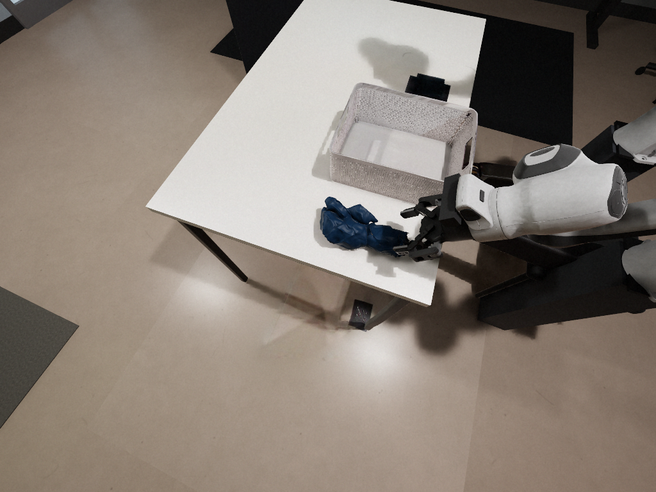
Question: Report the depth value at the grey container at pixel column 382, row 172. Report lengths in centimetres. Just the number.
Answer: 63.7

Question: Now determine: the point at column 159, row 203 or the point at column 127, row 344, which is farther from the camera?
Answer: point at column 127, row 344

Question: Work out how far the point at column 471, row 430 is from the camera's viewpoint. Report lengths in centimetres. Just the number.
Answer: 113.1

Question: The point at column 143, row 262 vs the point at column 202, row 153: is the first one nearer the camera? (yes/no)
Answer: No

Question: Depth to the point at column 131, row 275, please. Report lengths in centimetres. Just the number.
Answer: 140.6

